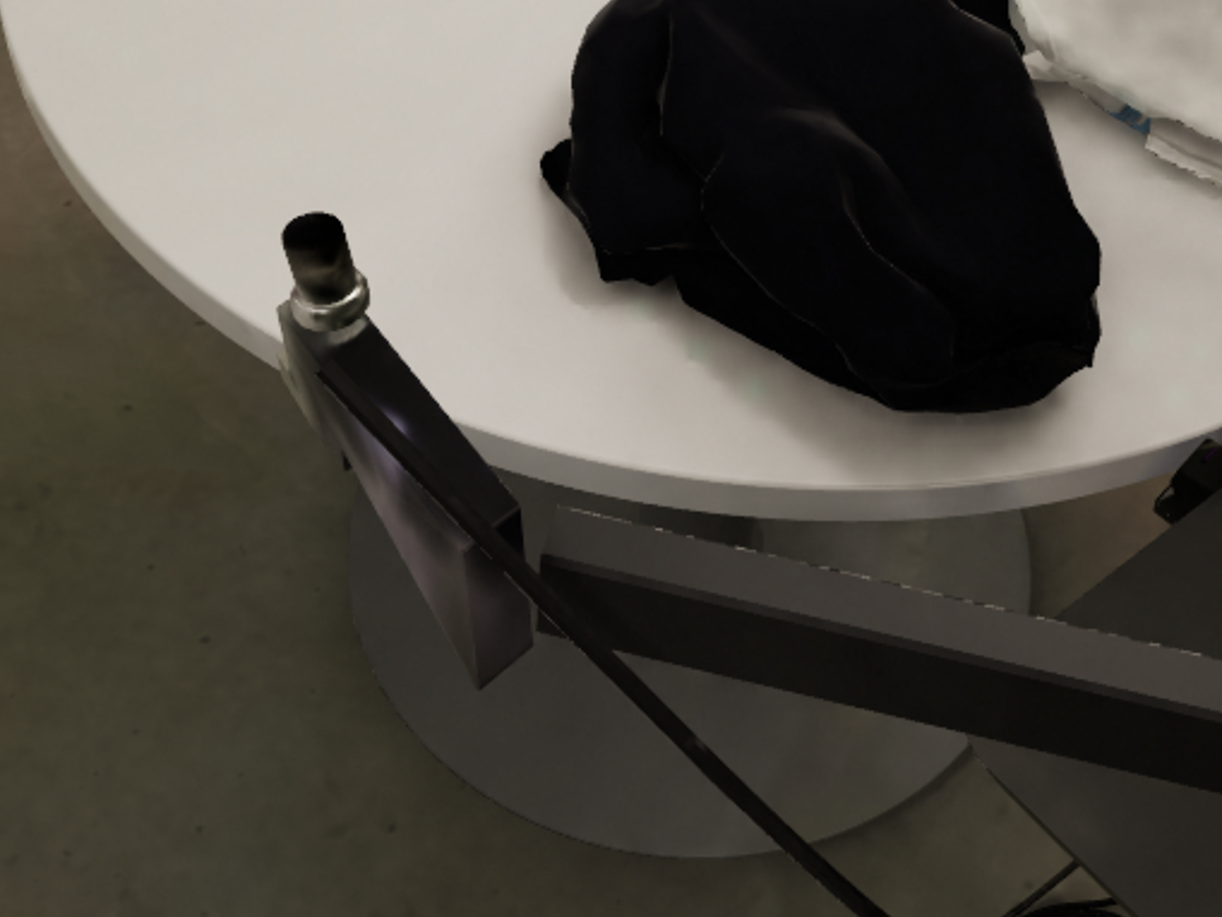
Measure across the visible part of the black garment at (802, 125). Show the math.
Real size: about 27.1 cm
Opposite edges: (583, 33), (1101, 252)
Apparent size = sqrt((1101 - 583)^2 + (252 - 33)^2) = 562 px
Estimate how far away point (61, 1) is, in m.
1.05
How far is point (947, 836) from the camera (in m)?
1.54
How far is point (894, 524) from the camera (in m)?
1.73
